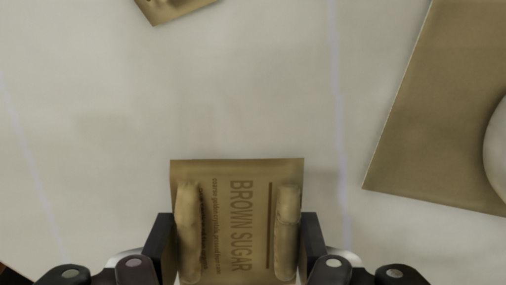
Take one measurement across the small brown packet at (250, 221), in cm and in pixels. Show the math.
Real span ~ 4.7 cm
Endpoints: (175, 221), (300, 221)
Span in the image = 300 - 175 = 125 px
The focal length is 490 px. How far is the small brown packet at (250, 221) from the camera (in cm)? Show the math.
Distance = focal length * real span / span in the image = 490 * 4.7 / 125 = 18.4 cm
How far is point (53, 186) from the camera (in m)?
0.236
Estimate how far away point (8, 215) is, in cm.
24.3
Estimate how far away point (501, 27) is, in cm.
20.3
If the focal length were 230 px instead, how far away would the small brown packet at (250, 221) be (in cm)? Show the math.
Distance = focal length * real span / span in the image = 230 * 4.7 / 125 = 8.6 cm
